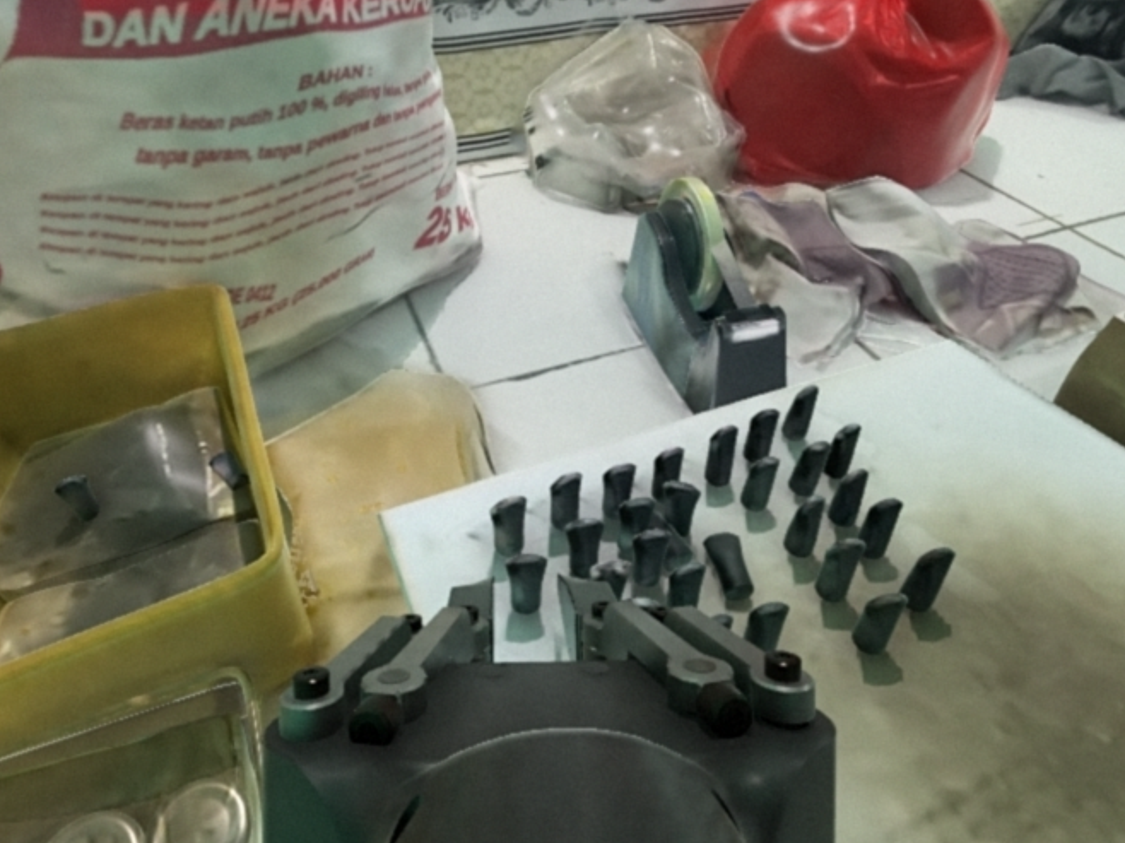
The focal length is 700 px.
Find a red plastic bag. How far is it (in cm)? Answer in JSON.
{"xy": [831, 89], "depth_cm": 65.2}
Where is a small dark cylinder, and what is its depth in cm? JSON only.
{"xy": [530, 571], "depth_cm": 22.6}
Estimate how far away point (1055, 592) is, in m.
0.246
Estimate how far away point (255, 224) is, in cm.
40.2
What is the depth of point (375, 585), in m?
0.348
